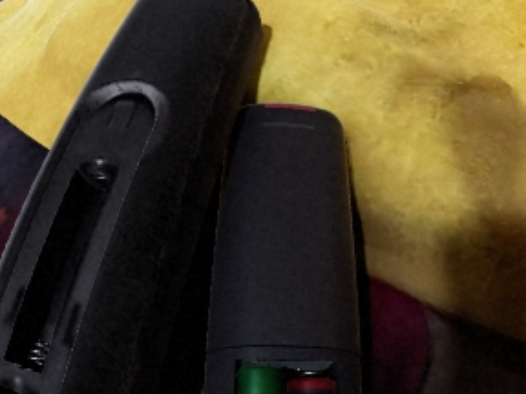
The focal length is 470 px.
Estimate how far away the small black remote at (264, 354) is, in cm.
10.6
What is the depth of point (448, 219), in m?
0.13
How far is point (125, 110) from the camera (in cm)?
11.0
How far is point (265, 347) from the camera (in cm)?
9.3
